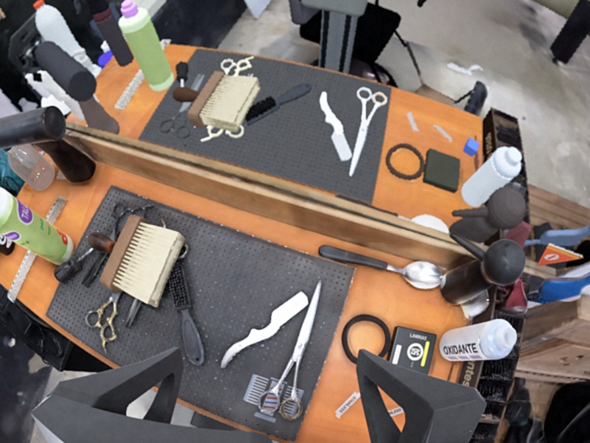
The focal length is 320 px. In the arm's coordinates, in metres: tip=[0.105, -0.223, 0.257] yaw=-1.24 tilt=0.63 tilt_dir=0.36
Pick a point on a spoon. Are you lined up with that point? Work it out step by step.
Spoon: pixel (432, 276)
Spot straight below the gripper: (279, 354)
Offset right in the picture ≈ 0.220 m
Offset up in the picture ≈ 0.096 m
Picture right, in the arm's axes = (cos(yaw), sin(yaw)) = (cos(-1.24), sin(-1.24)) = (0.325, -0.946)
Picture up, in the arm's axes = (-sin(yaw), cos(yaw)) = (0.946, 0.325)
Move = offset right × picture right + offset up × picture up = 0.220 × (0.325, -0.946) + 0.096 × (0.946, 0.325) = (0.162, -0.177) m
Target = tip + move = (0.105, -0.223) + (0.162, -0.177) = (0.267, -0.400) m
Distance to move = √(0.162² + (-0.177)²) = 0.240 m
Lined up (within 0.02 m)? 0.240 ≥ 0.02, so no
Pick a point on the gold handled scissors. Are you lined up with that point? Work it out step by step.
Gold handled scissors: pixel (114, 299)
Spot straight below the gripper: (279, 354)
Offset right in the picture ≈ -0.236 m
Offset up in the picture ≈ 0.060 m
Picture right, in the arm's axes = (cos(yaw), sin(yaw)) = (cos(-1.24), sin(-1.24)) = (0.325, -0.946)
Picture up, in the arm's axes = (-sin(yaw), cos(yaw)) = (0.946, 0.325)
Move = offset right × picture right + offset up × picture up = -0.236 × (0.325, -0.946) + 0.060 × (0.946, 0.325) = (-0.020, 0.243) m
Target = tip + move = (0.105, -0.223) + (-0.020, 0.243) = (0.085, 0.020) m
Distance to move = √((-0.020)² + 0.243²) = 0.244 m
Lined up (within 0.02 m)? 0.244 ≥ 0.02, so no
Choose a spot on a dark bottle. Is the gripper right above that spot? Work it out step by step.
Dark bottle: pixel (481, 277)
Spot straight below the gripper: (279, 354)
Offset right in the picture ≈ 0.240 m
Offset up in the picture ≈ 0.068 m
Picture right, in the arm's axes = (cos(yaw), sin(yaw)) = (cos(-1.24), sin(-1.24)) = (0.325, -0.946)
Picture up, in the arm's axes = (-sin(yaw), cos(yaw)) = (0.946, 0.325)
Move = offset right × picture right + offset up × picture up = 0.240 × (0.325, -0.946) + 0.068 × (0.946, 0.325) = (0.142, -0.205) m
Target = tip + move = (0.105, -0.223) + (0.142, -0.205) = (0.247, -0.428) m
Distance to move = √(0.142² + (-0.205)²) = 0.249 m
Lined up (within 0.02 m)? 0.249 ≥ 0.02, so no
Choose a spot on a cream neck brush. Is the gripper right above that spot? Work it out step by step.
Cream neck brush: pixel (149, 264)
Spot straight below the gripper: (279, 354)
Offset right in the picture ≈ -0.166 m
Offset up in the picture ≈ 0.105 m
Picture right, in the arm's axes = (cos(yaw), sin(yaw)) = (cos(-1.24), sin(-1.24)) = (0.325, -0.946)
Picture up, in the arm's axes = (-sin(yaw), cos(yaw)) = (0.946, 0.325)
Move = offset right × picture right + offset up × picture up = -0.166 × (0.325, -0.946) + 0.105 × (0.946, 0.325) = (0.045, 0.191) m
Target = tip + move = (0.105, -0.223) + (0.045, 0.191) = (0.150, -0.032) m
Distance to move = √(0.045² + 0.191²) = 0.196 m
Lined up (within 0.02 m)? 0.196 ≥ 0.02, so no
